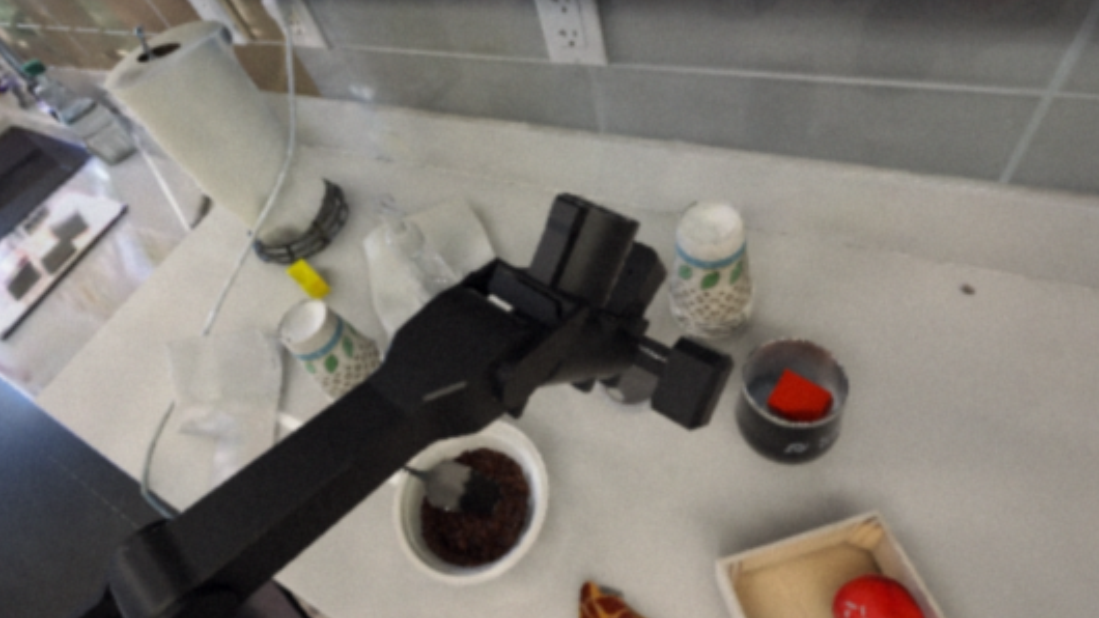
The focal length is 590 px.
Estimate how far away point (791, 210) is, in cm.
67.9
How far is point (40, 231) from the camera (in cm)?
118.8
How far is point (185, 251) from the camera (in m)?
1.02
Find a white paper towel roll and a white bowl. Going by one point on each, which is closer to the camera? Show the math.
White paper towel roll: at (229, 142), depth ≈ 75.8 cm
White bowl: at (533, 463), depth ≈ 56.6 cm
Compare the depths: 56.6 < 75.8
Closer to the camera: white bowl
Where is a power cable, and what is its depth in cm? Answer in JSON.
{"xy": [276, 11], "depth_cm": 80.2}
